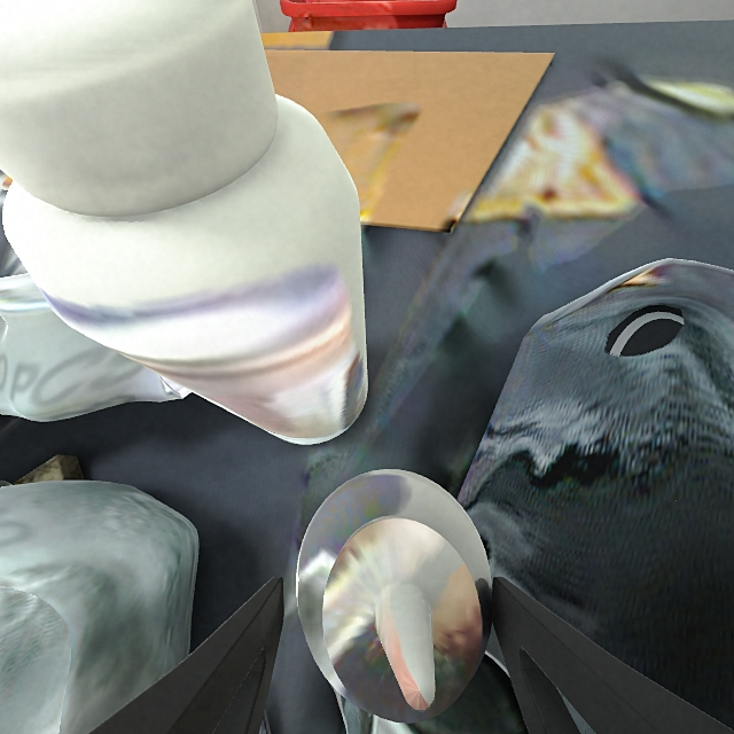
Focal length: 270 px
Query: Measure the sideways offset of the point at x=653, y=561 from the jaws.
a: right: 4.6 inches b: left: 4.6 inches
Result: a
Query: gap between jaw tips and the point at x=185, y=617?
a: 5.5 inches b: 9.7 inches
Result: a
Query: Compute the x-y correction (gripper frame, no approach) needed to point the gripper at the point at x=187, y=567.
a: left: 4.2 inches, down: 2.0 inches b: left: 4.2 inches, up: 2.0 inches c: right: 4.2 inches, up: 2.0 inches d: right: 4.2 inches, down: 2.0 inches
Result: a
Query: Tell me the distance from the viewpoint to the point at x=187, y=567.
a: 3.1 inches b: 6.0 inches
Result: b
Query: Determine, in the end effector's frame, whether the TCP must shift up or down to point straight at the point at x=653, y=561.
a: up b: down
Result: b
